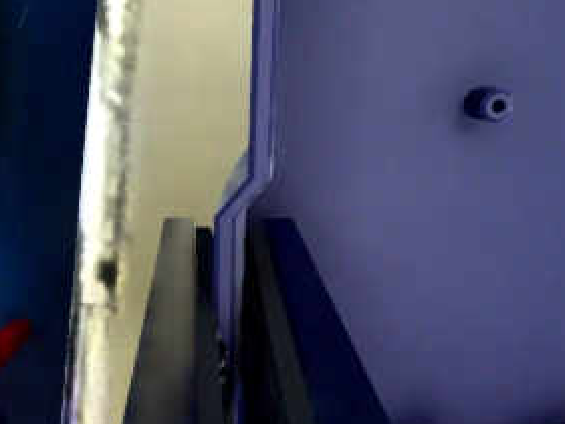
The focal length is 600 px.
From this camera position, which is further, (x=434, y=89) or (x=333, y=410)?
(x=434, y=89)

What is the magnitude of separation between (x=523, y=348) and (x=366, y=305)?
0.026 metres

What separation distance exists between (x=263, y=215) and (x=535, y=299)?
0.044m

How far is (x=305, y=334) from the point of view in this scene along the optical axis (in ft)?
0.186

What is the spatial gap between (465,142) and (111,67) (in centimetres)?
11.9

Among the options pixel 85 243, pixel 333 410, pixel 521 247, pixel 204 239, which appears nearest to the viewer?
pixel 333 410

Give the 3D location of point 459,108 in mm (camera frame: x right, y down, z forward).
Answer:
(23, -14, 87)

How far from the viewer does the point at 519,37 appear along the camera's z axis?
0.280 ft

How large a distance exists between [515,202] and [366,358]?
1.25 inches

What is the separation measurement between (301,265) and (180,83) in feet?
0.402

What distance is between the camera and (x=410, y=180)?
8.9cm

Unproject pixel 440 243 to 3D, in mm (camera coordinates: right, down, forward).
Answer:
(23, 5, 92)

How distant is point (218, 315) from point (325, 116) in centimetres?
3.6

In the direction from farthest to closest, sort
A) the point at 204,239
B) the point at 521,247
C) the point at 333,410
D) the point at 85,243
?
the point at 85,243
the point at 521,247
the point at 204,239
the point at 333,410

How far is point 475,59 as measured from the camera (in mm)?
85

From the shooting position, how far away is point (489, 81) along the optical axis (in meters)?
0.086

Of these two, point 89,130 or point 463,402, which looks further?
point 89,130

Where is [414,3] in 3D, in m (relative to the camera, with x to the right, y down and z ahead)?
(0.016, -0.027, 0.082)

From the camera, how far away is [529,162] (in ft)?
0.298

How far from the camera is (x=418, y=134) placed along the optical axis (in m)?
0.087

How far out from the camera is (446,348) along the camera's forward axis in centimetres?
9.8

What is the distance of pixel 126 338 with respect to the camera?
0.173 meters

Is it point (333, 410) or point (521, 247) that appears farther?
point (521, 247)
